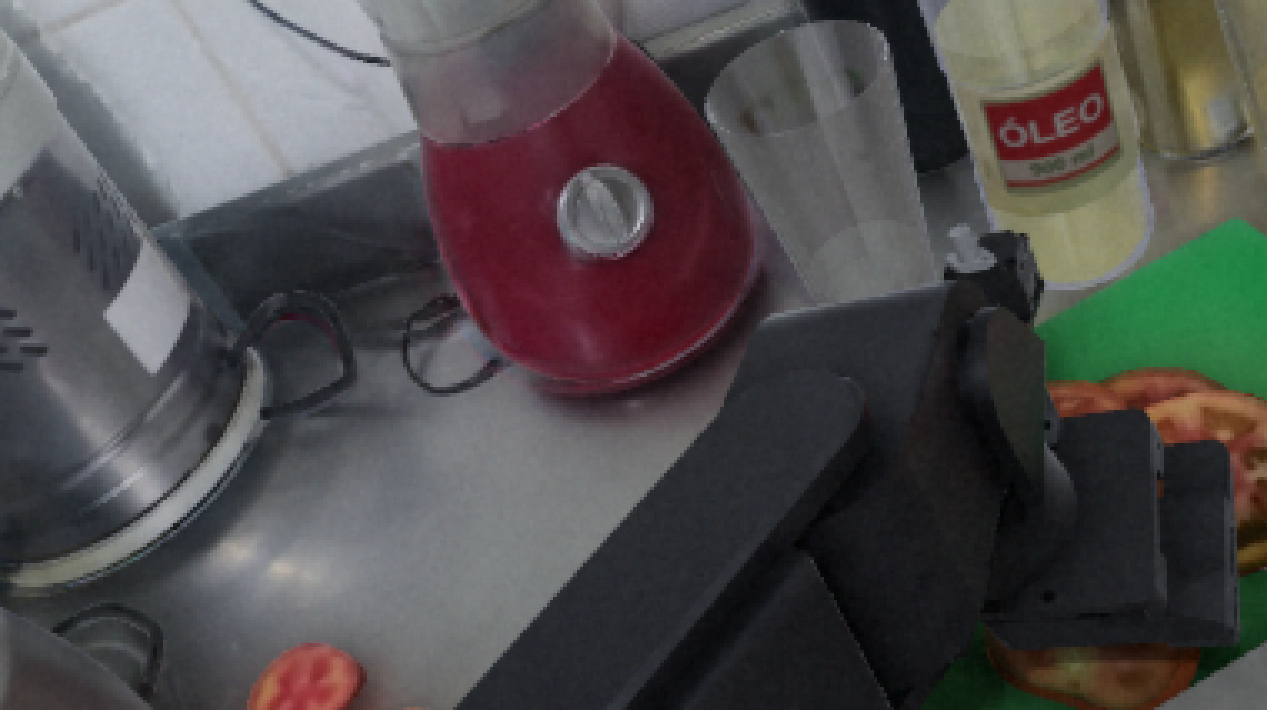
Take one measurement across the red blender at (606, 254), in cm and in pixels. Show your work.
True size ≈ 13.8 cm
Endpoints: (540, 123), (662, 362)
Size in pixels = √((662 − 540)² + (362 − 123)²) = 268 px
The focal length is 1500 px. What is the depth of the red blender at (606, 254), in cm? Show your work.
Distance = focal length × true size / size in pixels = 1500 × 13.8 / 268 = 77.2 cm
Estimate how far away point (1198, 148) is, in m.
0.734
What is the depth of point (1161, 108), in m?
0.726
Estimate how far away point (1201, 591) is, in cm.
44.4
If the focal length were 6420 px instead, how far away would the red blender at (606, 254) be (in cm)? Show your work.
Distance = focal length × true size / size in pixels = 6420 × 13.8 / 268 = 330.6 cm
